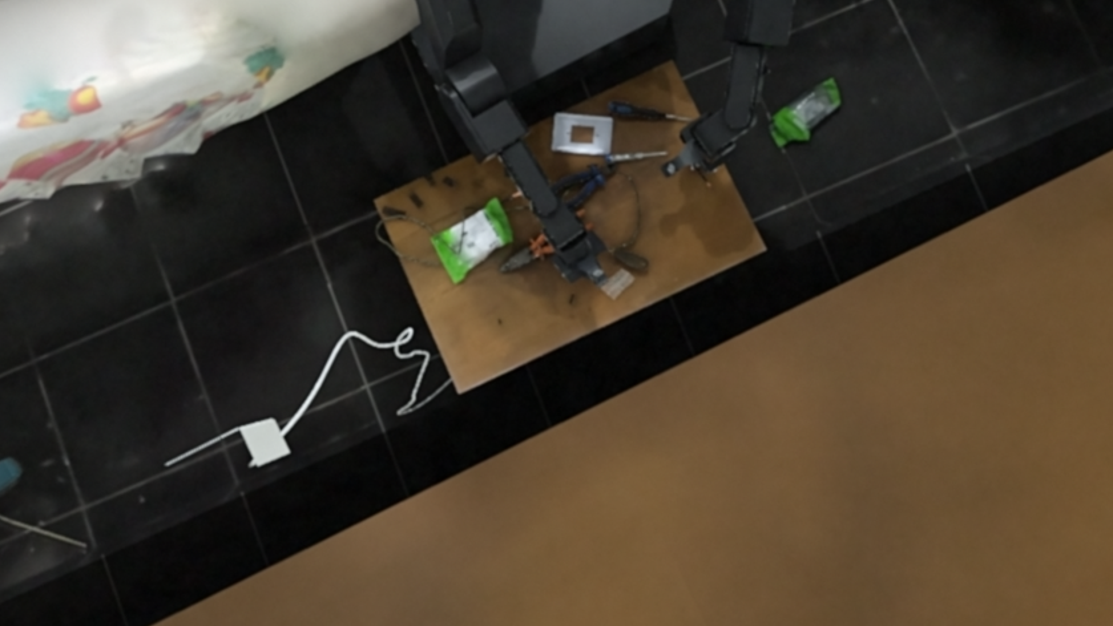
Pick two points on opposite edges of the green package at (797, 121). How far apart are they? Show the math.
Actual span: about 19.1 cm
Endpoints: (774, 139), (838, 91)
Span in pixels = sqrt((838 - 774)^2 + (139 - 91)^2) = 80 px
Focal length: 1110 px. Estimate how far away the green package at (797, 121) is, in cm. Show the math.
Distance = focal length * actual span / span in pixels = 1110 * 19.1 / 80 = 265.0 cm
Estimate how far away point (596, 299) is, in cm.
227.9
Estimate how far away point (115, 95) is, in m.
2.24
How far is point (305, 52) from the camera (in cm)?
223.4
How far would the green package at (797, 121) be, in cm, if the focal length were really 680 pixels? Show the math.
Distance = focal length * actual span / span in pixels = 680 * 19.1 / 80 = 162.4 cm
